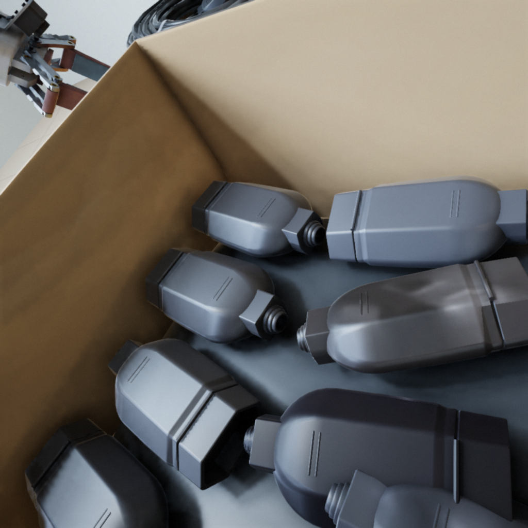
Estimate the camera's range to the socket housing at (219,283). 8.3 inches.
Tell me if the socket housing at (219,283) would slide into a 1 inch opening without touching the sides. Nope.
